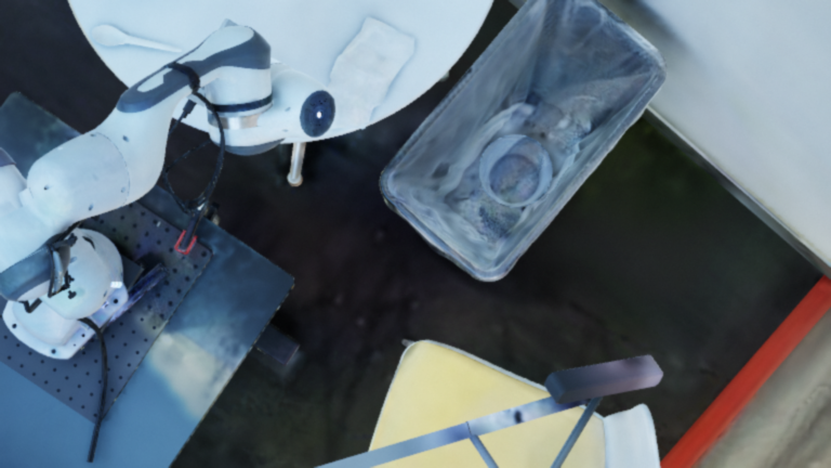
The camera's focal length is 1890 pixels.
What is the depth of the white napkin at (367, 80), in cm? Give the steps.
Real span ≈ 9.9 cm
Opposite edges: (335, 60), (386, 92)
Span in pixels = √((386 - 335)² + (92 - 60)²) = 60 px
Distance from the camera = focal length × real span / span in pixels = 1890 × 9.9 / 60 = 311.9 cm
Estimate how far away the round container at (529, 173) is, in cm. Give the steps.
Real span ≈ 15.0 cm
Opposite edges: (489, 197), (541, 145)
Span in pixels = √((541 - 489)² + (197 - 145)²) = 74 px
Distance from the camera = focal length × real span / span in pixels = 1890 × 15.0 / 74 = 383.1 cm
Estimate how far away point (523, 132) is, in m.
3.960
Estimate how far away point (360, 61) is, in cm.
310.0
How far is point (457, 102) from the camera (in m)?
3.466
